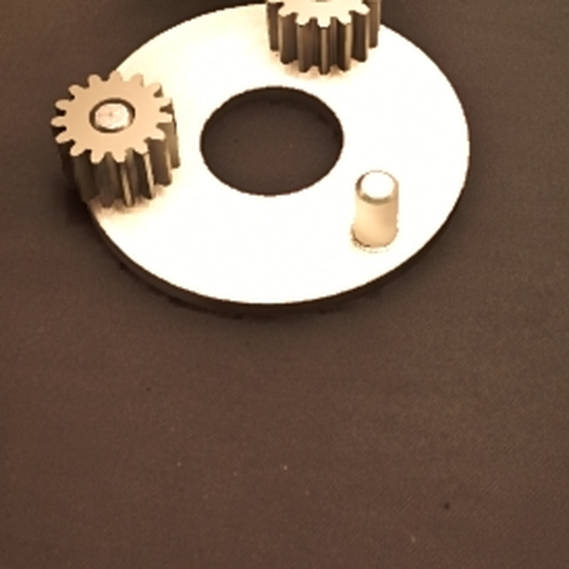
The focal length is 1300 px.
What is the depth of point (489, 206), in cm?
44.6
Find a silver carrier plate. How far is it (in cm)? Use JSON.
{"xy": [206, 252], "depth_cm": 43.2}
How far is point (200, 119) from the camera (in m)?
0.469
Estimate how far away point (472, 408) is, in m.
0.399
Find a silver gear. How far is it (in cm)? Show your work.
Location: (88, 150)
Edge pixels: (105, 81), (130, 207)
Apparent span = √((130 - 105)² + (207 - 81)²) = 128 px
Physical span ≈ 4.5 cm
Distance = focal length × physical span / apparent span = 1300 × 4.5 / 128 = 45.7 cm
